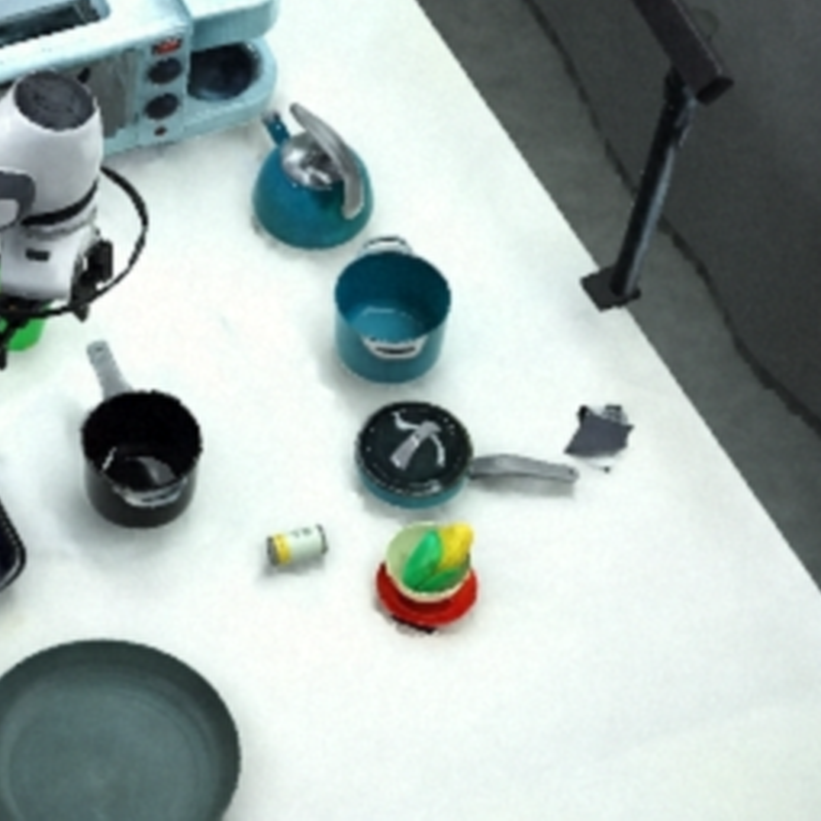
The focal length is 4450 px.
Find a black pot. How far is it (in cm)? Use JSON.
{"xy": [146, 471], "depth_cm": 427.5}
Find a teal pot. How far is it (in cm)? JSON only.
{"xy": [413, 297], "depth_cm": 439.4}
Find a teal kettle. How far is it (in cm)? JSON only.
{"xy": [339, 214], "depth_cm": 442.4}
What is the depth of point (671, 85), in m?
4.20
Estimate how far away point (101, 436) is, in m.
4.26
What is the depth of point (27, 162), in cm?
374.7
